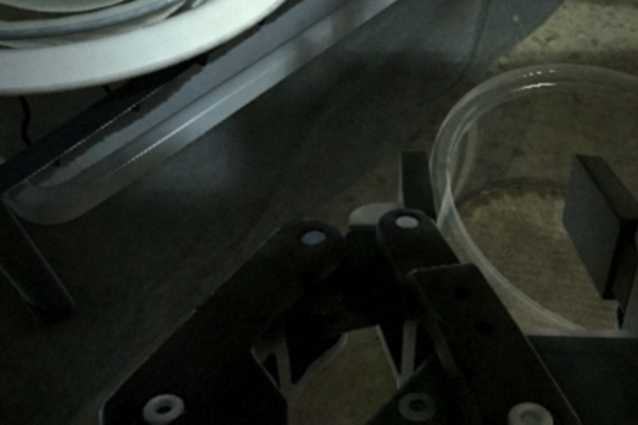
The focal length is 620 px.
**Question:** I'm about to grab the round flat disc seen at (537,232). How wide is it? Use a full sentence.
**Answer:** The real-world width of the round flat disc seen at (537,232) is close to 0.023 metres.

